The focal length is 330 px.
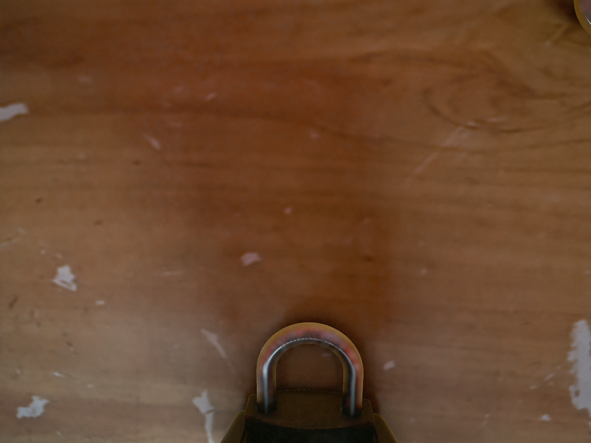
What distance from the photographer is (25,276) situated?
3.46 inches

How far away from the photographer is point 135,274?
0.282 feet

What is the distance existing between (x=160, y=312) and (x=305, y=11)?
8.2cm

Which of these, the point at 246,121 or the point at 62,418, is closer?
the point at 246,121

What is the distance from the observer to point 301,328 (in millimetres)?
77

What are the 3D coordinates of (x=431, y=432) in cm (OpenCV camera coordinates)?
(3.8, 5.9, 9.2)

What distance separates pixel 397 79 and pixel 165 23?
5.3 cm

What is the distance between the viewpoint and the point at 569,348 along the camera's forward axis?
0.276 feet

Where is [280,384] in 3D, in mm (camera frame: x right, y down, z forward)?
(-4, 45, 91)

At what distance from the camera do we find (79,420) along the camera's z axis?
0.319ft

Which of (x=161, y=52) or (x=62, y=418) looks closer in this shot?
(x=161, y=52)

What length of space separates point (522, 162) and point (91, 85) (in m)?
0.101

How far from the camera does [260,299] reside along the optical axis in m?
0.086

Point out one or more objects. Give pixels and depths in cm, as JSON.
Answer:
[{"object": "black padlock", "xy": [300, 406], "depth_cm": 8.4}]

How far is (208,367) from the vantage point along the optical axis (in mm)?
91

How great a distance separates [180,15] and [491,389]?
0.394ft

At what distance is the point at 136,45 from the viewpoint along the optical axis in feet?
0.243
